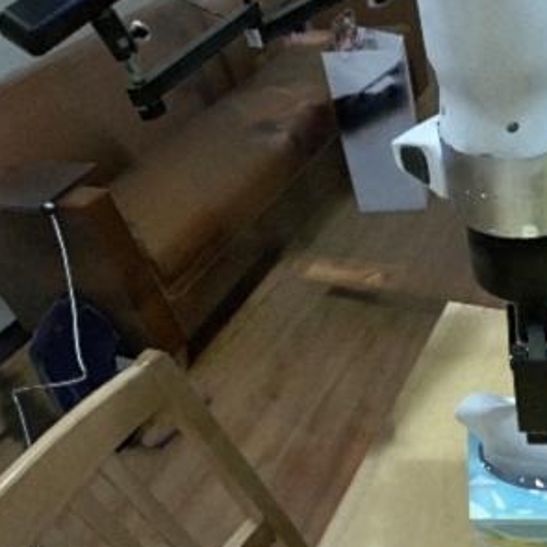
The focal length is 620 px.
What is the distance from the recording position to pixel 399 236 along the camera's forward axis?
2.29 meters

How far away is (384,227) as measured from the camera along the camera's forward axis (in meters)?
2.37

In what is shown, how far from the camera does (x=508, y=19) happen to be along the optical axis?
0.778ft

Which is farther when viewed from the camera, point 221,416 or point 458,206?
point 221,416

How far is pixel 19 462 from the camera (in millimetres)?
668

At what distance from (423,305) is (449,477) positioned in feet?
4.54

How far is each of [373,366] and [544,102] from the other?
63.20 inches

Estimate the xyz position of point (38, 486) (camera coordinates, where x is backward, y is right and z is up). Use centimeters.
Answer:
(-67.0, -23.4, -21.8)

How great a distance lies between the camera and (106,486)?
1781mm

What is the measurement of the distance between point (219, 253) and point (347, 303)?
45.8cm

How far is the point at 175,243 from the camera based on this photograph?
184.3cm

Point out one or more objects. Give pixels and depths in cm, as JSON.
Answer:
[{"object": "tissue box", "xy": [546, 525], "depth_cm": 42.2}, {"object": "chair", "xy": [69, 455], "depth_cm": 69.3}]

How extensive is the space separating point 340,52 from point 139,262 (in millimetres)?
988

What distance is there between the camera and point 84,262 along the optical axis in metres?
1.77

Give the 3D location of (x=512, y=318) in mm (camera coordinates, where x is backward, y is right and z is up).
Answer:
(-367, 151, -28)

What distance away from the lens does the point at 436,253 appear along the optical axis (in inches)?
84.35
